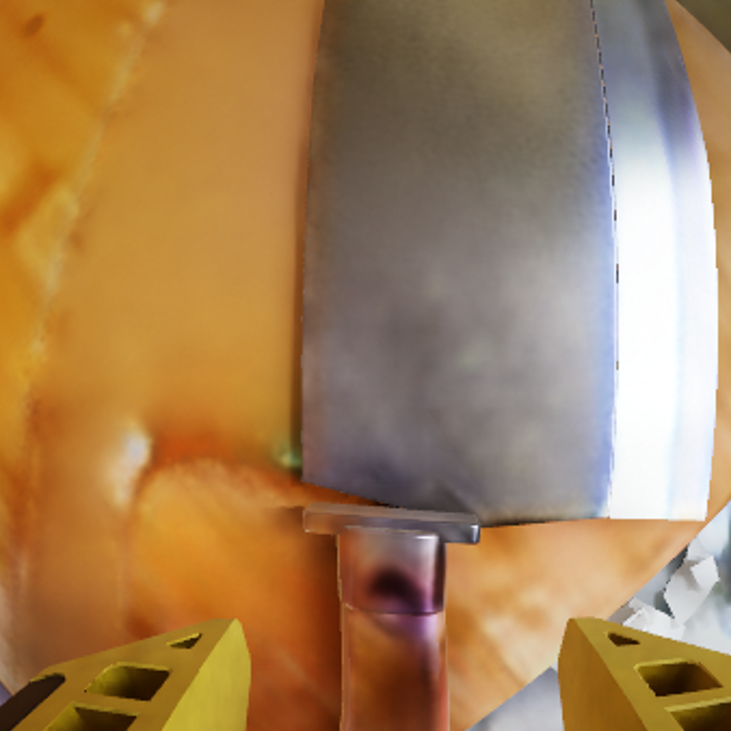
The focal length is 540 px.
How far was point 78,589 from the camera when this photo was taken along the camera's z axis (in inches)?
4.54

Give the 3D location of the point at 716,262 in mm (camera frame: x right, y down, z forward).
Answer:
(83, -29, 111)

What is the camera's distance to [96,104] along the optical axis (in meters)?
0.12

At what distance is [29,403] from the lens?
0.391 feet

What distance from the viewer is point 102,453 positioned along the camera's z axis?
117mm

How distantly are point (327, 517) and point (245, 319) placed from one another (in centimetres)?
4.7

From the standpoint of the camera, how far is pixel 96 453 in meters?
0.12

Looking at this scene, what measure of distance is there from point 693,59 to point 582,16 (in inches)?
1.32

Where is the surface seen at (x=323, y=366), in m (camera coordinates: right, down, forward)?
(-0.009, 0.000, 0.111)

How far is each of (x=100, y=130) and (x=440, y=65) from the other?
8.5 cm

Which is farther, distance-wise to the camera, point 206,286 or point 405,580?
point 206,286

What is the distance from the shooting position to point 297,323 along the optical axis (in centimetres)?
11.6

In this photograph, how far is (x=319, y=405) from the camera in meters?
0.11

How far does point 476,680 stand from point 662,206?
0.12 meters

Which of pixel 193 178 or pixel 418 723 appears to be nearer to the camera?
pixel 418 723

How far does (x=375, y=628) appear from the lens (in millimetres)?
94
